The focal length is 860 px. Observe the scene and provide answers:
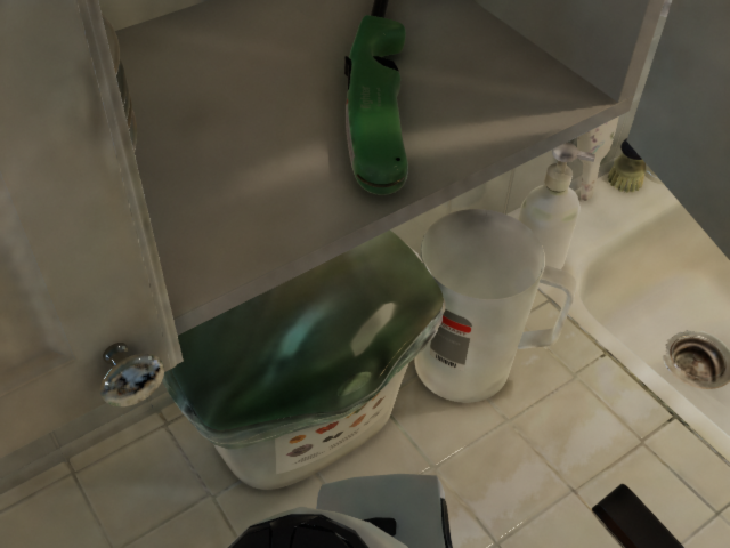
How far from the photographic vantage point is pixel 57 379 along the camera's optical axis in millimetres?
417

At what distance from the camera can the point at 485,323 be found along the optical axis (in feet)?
2.961

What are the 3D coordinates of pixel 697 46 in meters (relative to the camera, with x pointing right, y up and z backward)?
(0.205, 0.140, -0.527)

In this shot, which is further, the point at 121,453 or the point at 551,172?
the point at 551,172

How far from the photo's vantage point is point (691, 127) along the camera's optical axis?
0.550m

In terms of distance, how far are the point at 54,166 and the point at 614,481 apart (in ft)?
2.618

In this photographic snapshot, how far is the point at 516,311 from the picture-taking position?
0.901m

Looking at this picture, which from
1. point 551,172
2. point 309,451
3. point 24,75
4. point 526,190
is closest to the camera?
point 24,75

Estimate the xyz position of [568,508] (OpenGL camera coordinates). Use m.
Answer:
(0.225, -0.259, -0.944)

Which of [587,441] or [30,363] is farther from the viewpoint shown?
[587,441]

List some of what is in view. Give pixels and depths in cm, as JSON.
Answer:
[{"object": "dish brush", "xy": [627, 171], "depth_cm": 126.1}, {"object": "green long lighter", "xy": [378, 103], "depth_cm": 57.4}, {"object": "frosted jug", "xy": [471, 246], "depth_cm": 99.9}, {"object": "container", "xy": [274, 426], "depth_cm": 79.6}]

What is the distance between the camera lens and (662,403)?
1038mm

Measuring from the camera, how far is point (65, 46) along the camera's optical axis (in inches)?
12.11

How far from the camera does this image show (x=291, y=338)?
0.819 m

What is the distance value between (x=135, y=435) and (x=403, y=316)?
0.363m

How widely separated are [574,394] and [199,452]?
0.453 metres

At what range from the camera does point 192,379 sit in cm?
78.8

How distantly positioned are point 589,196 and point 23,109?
1.056 meters
